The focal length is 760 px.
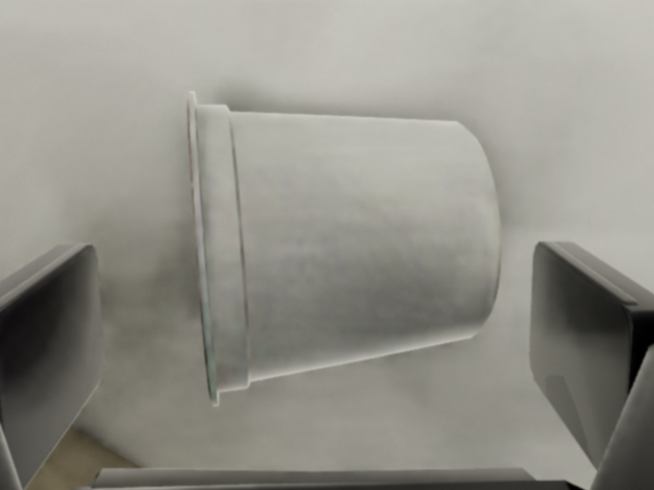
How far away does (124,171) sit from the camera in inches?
5.70

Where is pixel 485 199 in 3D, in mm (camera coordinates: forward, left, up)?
(111, -23, 7)

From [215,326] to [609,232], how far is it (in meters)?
0.086

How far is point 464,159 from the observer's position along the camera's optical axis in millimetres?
114

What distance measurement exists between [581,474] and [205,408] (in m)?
0.088

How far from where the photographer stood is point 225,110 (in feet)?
0.374

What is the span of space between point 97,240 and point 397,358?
67 mm

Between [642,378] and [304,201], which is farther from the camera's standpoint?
[304,201]

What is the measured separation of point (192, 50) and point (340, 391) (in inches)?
3.07

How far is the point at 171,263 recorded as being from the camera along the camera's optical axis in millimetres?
153

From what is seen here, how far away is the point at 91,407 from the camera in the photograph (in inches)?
6.58

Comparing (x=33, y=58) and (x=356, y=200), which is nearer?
(x=356, y=200)

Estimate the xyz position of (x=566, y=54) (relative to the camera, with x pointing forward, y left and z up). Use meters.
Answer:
(0.136, -0.043, 0.034)

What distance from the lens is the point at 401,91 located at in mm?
139

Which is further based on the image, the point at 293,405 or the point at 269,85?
the point at 293,405

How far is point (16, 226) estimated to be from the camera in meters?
0.149

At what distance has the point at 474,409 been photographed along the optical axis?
0.551 feet
